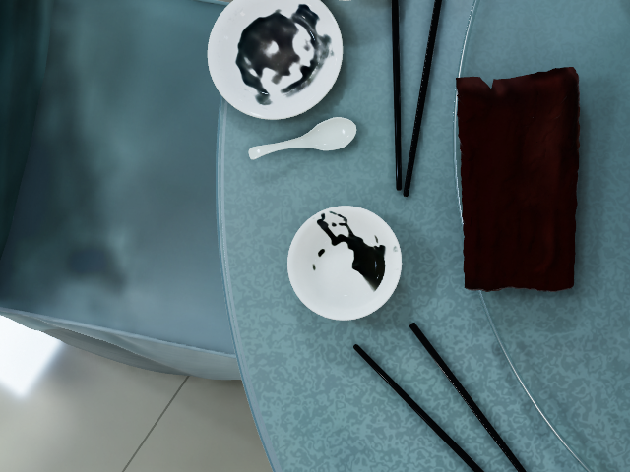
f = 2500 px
greater camera distance (point x=57, y=275, the dark red slab at x=520, y=172): point x=57, y=275
spatial distance the black chopstick at x=418, y=124 to the white bowl at x=341, y=278: 0.2 m
camera-to-white bowl at x=341, y=278 distance: 2.6 m
the white plate at x=300, y=60 camera range: 2.6 m
depth to the black chopstick at x=418, y=124: 2.6 m
